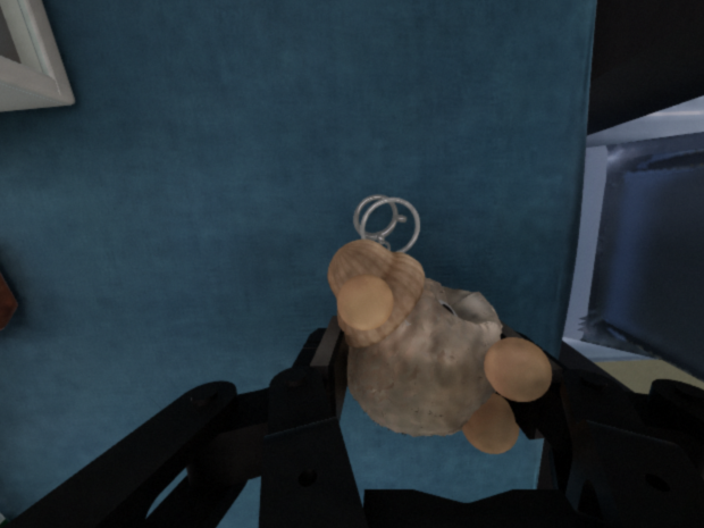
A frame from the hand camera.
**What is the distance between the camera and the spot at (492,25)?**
About 148 mm.

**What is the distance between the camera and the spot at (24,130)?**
About 191 mm.

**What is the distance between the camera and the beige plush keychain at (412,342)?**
About 78 mm.

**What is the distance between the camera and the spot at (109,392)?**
About 225 mm.

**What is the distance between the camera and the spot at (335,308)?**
About 192 mm.

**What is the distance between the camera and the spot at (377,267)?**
About 85 mm.

